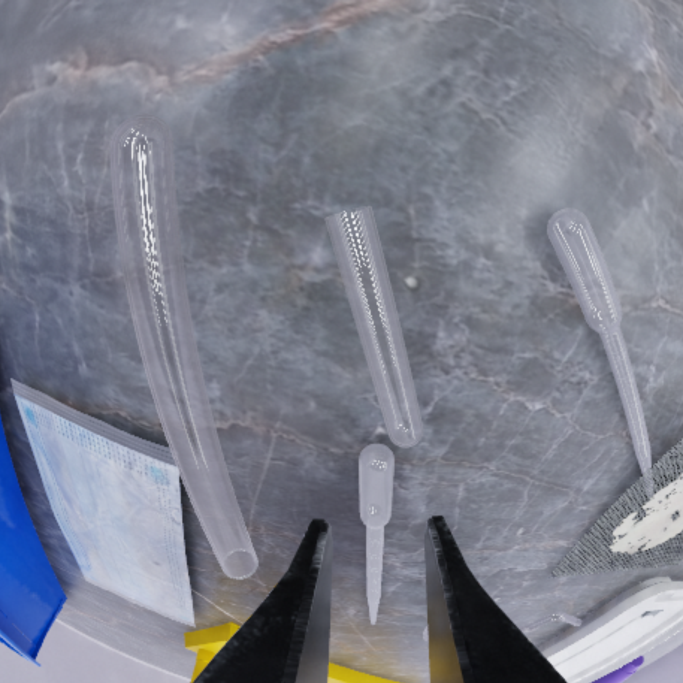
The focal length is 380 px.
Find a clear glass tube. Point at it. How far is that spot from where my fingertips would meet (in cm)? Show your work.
Where the fingertips would meet: pixel (380, 546), depth ≈ 12.2 cm
Clear glass tube: pixel (368, 305), depth ≈ 9.6 cm
Ahead = object depth − fingertip depth = 9.6 − 12.2 = -2.6 cm
Right of the fingertips ≈ -0.4 cm
Down from the fingertips ≈ -7.8 cm
Distance = √(ahead² + right² + down²) = √((-2.6)² + (-0.4)² + (-7.8)²) = 8.2 cm
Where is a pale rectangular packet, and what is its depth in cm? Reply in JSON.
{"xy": [88, 483], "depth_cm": 14.1}
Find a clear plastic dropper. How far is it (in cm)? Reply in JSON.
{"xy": [378, 477], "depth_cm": 12.2}
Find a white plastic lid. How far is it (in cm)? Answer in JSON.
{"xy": [617, 629], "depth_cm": 24.6}
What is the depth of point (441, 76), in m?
0.079
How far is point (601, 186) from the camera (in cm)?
9.1
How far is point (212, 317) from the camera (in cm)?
11.1
